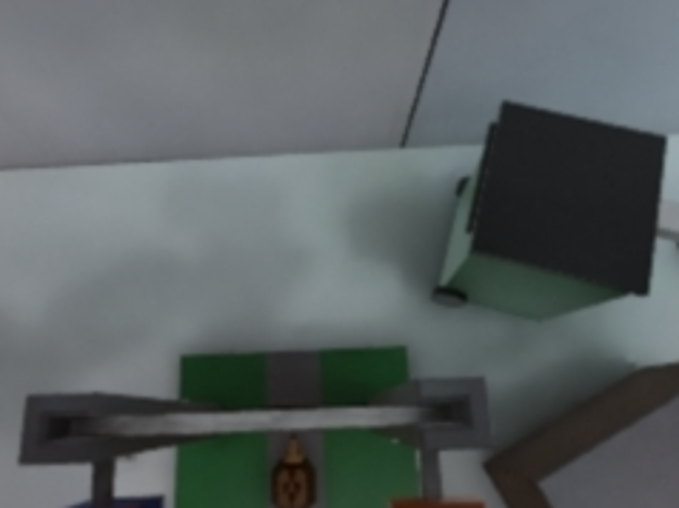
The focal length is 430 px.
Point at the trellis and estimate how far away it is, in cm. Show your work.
Location: (286, 420)
Opposite edges: (68, 428), (450, 413)
Size in the image = √((450 - 68)² + (428 - 413)²) = 382 px
True size ≈ 14.9 cm
Distance = focal length × true size / size in the image = 430 × 14.9 / 382 = 16.8 cm
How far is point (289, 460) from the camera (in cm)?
32.0
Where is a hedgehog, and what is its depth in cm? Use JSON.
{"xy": [283, 492], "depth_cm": 30.6}
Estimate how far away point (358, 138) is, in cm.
39.8
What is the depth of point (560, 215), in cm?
26.5
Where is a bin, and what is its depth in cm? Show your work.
Location: (549, 175)
Opposite edges: (551, 319), (595, 119)
Size in the image = √((595 - 551)² + (319 - 119)²) = 205 px
True size ≈ 14.2 cm
Distance = focal length × true size / size in the image = 430 × 14.2 / 205 = 29.8 cm
